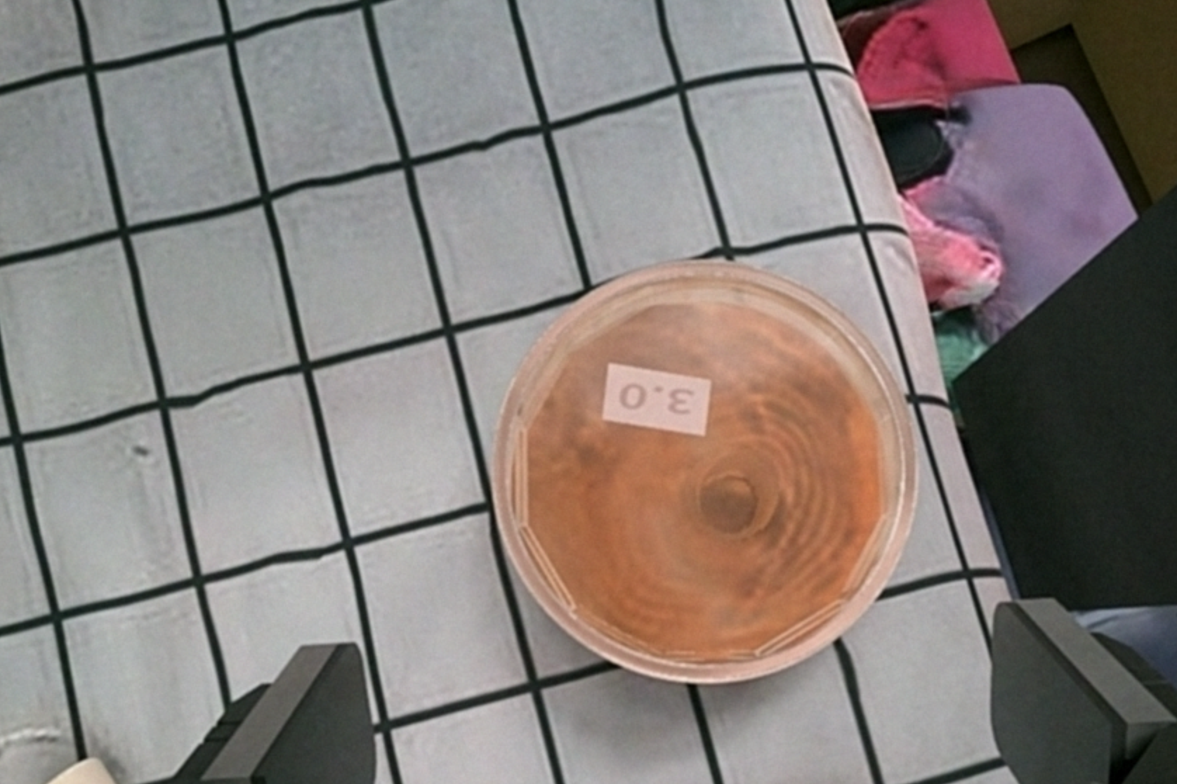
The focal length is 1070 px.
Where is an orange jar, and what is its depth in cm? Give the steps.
Pixel: (631, 512)
Endpoints: (566, 331), (843, 608)
Apparent span = sqrt((843 - 566)^2 + (608 - 331)^2) = 392 px
Actual span ≈ 7.7 cm
Depth = focal length * actual span / apparent span = 1070 * 7.7 / 392 = 21.0 cm
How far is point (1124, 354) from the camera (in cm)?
41.4
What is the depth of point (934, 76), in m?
0.686
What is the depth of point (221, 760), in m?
0.111
